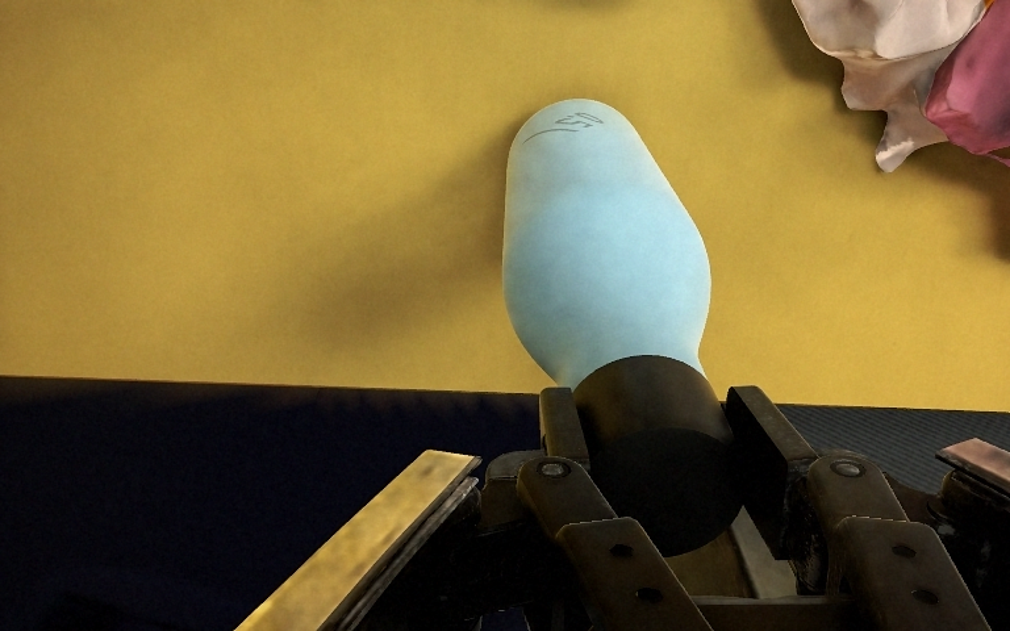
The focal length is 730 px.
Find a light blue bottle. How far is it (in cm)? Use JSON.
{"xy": [583, 308], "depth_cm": 19.5}
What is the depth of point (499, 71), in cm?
37.3
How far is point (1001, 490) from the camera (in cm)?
11.1
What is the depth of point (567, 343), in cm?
19.3
